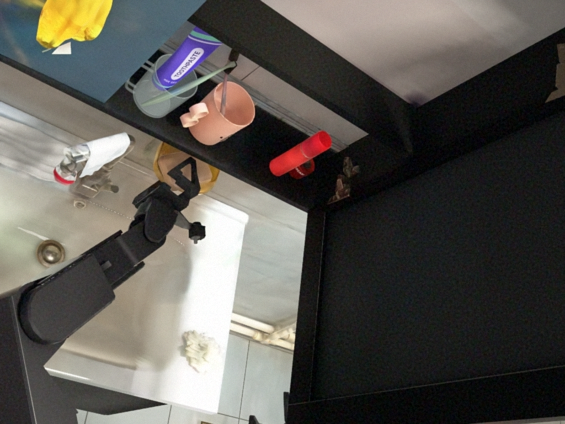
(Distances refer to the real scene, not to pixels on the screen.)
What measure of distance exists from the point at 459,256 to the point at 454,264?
0.01 meters

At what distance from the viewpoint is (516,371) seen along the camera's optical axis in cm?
76.5

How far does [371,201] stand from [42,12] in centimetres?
60.8

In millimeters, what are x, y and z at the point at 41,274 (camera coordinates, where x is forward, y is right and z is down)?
(958, -367, 94)

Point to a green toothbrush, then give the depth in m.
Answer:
[193,83], 1.046 m

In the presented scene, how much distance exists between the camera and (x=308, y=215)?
4.066 feet

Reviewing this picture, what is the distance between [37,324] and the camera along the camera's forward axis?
82.6cm

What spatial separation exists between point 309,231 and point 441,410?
0.48m

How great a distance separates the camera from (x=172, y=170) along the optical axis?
1162 millimetres

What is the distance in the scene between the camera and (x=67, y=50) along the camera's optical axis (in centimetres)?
83.5

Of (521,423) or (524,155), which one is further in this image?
(524,155)

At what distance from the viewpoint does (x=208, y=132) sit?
43.27 inches

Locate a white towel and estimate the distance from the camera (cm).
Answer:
(104, 151), 110.3 cm

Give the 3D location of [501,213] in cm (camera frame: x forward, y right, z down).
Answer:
(87.9, 30.6, 0.3)

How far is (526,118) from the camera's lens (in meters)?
0.90

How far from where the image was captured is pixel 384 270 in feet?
3.35

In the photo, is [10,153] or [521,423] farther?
[10,153]

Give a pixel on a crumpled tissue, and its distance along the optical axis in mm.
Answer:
(204, 346), 1344 mm

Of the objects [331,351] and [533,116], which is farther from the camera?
[331,351]

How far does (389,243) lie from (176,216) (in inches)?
15.73

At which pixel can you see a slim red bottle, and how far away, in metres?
[279, 168], 1.207 metres

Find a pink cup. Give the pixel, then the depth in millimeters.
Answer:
(197, 120), 1084 millimeters

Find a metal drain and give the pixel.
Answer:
(53, 252)
